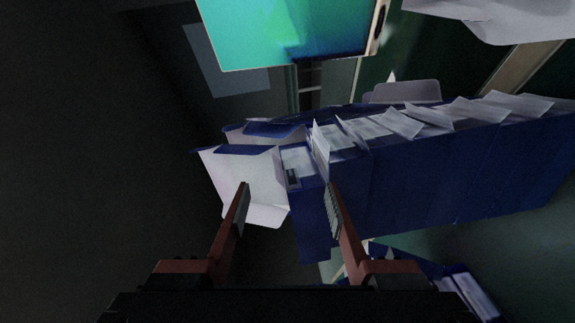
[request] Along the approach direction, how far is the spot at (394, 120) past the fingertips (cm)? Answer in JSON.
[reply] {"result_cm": 6.9}
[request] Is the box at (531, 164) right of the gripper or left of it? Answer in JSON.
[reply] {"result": "right"}
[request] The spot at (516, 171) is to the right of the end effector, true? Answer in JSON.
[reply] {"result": true}
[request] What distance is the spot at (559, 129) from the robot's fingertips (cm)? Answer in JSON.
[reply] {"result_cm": 27.2}
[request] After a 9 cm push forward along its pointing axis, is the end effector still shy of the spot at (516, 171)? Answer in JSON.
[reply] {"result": false}
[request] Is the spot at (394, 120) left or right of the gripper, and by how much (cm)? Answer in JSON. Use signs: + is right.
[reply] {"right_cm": 11.7}
